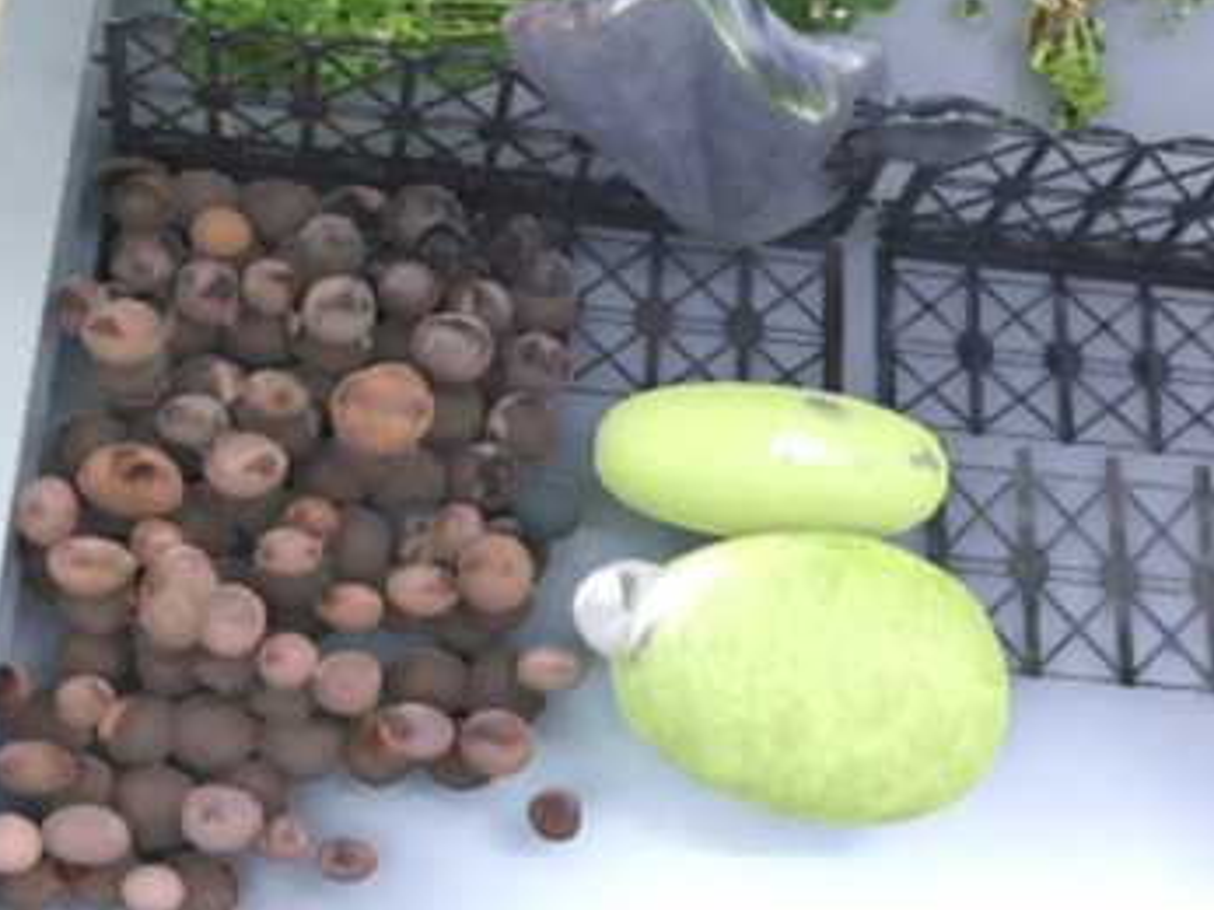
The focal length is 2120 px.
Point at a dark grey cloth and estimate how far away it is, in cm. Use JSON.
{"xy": [760, 89], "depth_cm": 88.0}
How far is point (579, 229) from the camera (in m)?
1.028
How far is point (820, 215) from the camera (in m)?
1.005
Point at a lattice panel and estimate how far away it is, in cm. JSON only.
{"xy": [1121, 589], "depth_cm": 97.1}
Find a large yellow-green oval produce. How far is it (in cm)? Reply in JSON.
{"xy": [869, 680], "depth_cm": 82.5}
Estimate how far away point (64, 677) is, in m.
0.915
